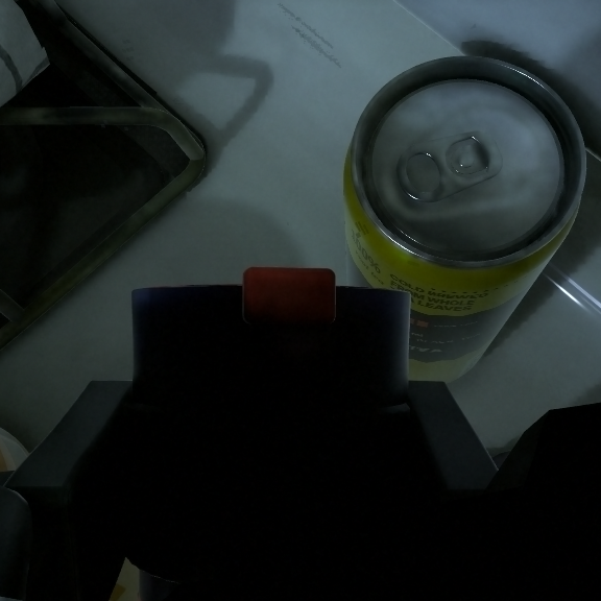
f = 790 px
[request] on the wrist cam picture how far up or down is the drink can @ (500,142) from where the fingers aim
[m] Use signs: + is down.
[reply] -0.040
[request] Current distance from fingertips to the grate @ (10,309) (m)?
[reply] 0.225
[request] The drink can @ (500,142) — how far ahead of the fingertips along the approach axis (m)?
[reply] 0.077
